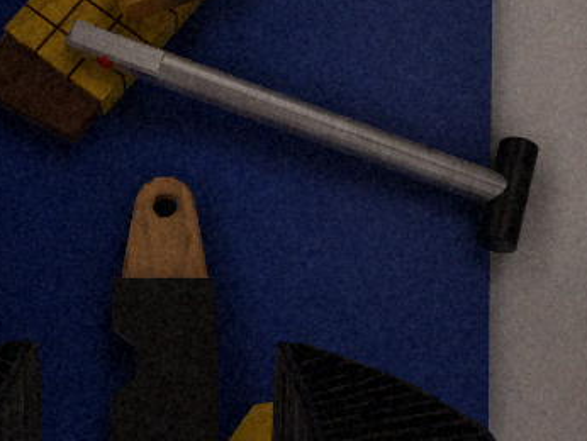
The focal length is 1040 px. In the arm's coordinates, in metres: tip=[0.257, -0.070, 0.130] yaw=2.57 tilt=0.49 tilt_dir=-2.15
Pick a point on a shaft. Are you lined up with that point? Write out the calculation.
Shaft: pixel (513, 165)
Going straight down, the gripper lands at: (160, 421)
Error right in the picture ≈ 0.081 m
Error up in the picture ≈ 0.058 m
Picture right, in the arm's axes = (cos(yaw), sin(yaw)) = (cos(2.57), sin(2.57)) = (-0.841, 0.541)
Picture up, in the arm's axes = (-sin(yaw), cos(yaw)) = (-0.541, -0.841)
Move = error right · picture right + error up · picture up = 0.081 · (-0.841, 0.541) + 0.058 · (-0.541, -0.841) = (-0.099, -0.005) m
New position = tip + move = (0.257, -0.070) + (-0.099, -0.005) = (0.158, -0.075) m
Length of the move = √((-0.099)² + (-0.005)²) = 0.099 m
Lined up (within 0.02 m)? 0.099 ≥ 0.02, so no
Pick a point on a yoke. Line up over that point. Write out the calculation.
Yoke: pixel (168, 323)
Going straight down, the gripper lands at: (160, 421)
Error right in the picture ≈ 0.002 m
Error up in the picture ≈ 0.021 m
Picture right, in the arm's axes = (cos(yaw), sin(yaw)) = (cos(2.57), sin(2.57)) = (-0.841, 0.541)
Picture up, in the arm's axes = (-sin(yaw), cos(yaw)) = (-0.541, -0.841)
Move = error right · picture right + error up · picture up = 0.002 · (-0.841, 0.541) + 0.021 · (-0.541, -0.841) = (-0.013, -0.017) m
New position = tip + move = (0.257, -0.070) + (-0.013, -0.017) = (0.244, -0.087) m
Length of the move = √((-0.013)² + (-0.017)²) = 0.021 m
Already lined up (within 0.02 m)? 0.021 ≥ 0.02, so no
